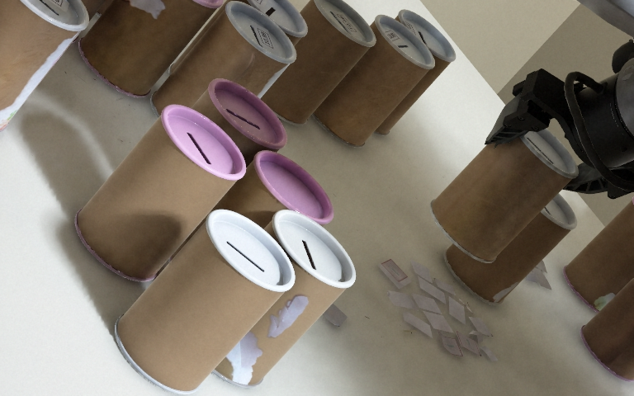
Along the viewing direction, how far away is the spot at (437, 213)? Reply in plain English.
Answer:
Maybe 1.56 m.
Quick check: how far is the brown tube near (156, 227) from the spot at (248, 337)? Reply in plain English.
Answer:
About 0.10 m, straight-line.
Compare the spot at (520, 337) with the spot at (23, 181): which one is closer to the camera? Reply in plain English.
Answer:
That's the spot at (23, 181).
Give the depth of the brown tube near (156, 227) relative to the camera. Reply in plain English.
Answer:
I'd say 1.30 m.
